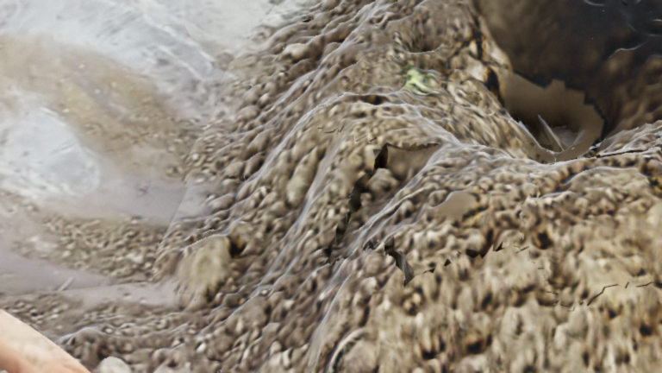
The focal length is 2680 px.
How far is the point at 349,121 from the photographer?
2.304 ft

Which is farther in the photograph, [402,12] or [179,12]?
[179,12]

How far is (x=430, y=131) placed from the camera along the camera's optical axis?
0.694 meters

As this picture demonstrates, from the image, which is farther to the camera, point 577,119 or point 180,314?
point 577,119

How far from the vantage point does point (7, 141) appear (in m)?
0.756

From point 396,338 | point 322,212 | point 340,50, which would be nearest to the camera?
point 396,338

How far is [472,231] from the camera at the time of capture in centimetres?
65.3

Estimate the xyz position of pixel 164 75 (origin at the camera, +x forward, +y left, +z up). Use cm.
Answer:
(77.2, 4.8, 3.2)

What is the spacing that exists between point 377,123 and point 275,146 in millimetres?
41

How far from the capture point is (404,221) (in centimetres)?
66.3

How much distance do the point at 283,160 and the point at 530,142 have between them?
0.069 metres

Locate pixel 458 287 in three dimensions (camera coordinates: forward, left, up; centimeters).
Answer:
(64.9, -3.1, -2.4)

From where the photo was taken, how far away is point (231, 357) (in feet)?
2.213

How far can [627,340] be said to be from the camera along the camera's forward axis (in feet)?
2.107

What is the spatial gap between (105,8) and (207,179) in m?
0.090

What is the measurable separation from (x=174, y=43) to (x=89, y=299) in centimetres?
10.9

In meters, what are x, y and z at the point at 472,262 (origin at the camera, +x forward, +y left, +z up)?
(0.650, -0.034, -0.018)

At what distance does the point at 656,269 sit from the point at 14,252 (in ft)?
0.586

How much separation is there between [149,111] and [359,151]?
90 mm

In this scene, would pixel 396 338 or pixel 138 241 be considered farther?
pixel 138 241

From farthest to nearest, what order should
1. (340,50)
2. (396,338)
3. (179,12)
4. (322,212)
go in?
1. (179,12)
2. (340,50)
3. (322,212)
4. (396,338)

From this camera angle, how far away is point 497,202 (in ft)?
2.154

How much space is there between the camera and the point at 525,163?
26.46 inches
